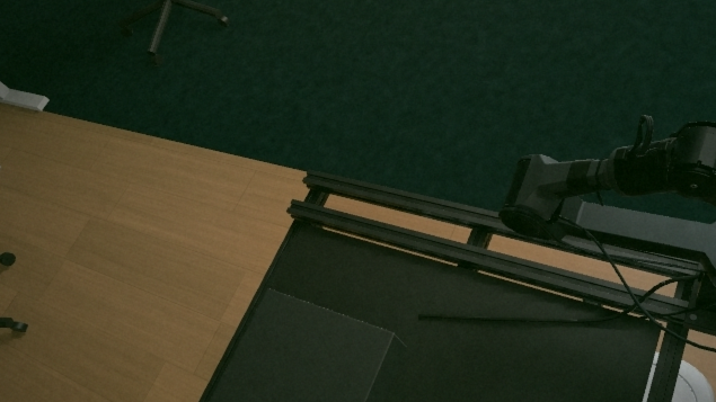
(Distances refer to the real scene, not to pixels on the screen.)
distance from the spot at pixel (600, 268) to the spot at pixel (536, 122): 22.2 inches.
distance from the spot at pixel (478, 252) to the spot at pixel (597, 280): 7.7 inches.
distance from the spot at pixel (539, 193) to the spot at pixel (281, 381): 20.4 inches.
